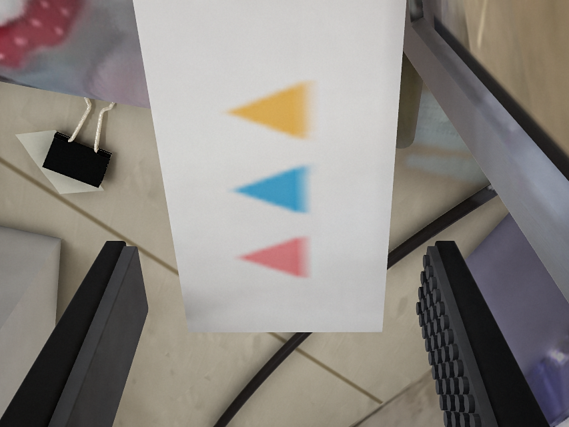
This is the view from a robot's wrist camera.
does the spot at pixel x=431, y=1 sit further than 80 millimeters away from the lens Yes.
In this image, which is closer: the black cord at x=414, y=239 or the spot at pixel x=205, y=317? The spot at pixel x=205, y=317.
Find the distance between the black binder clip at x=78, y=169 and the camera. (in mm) 264 millimeters.
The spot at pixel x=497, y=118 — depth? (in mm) 104 millimeters.
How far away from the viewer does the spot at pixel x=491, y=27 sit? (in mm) 108 millimeters.
